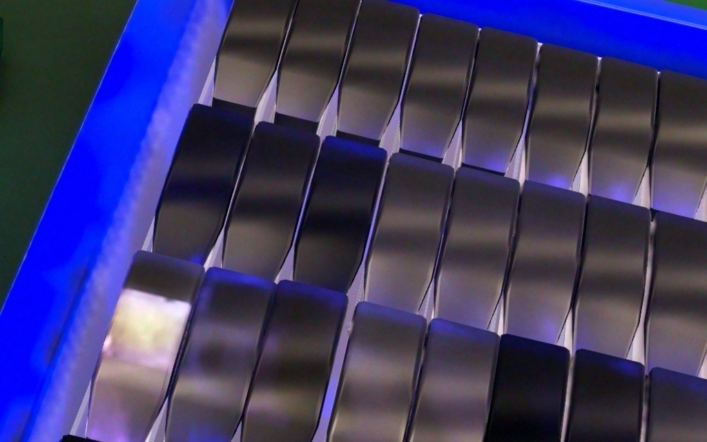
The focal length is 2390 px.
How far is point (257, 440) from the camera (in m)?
0.624
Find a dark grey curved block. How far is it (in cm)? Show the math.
Position in the image: (148, 295)
Edge pixels: (103, 339), (177, 361)
Size in pixels = sqrt((177 - 103)**2 + (361 - 339)**2) = 77 px
Actual size ~ 2.0 cm
Distance = focal length * actual size / size in pixels = 2390 * 2.0 / 77 = 62.1 cm
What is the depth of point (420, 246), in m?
0.704
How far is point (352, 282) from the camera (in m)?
0.697
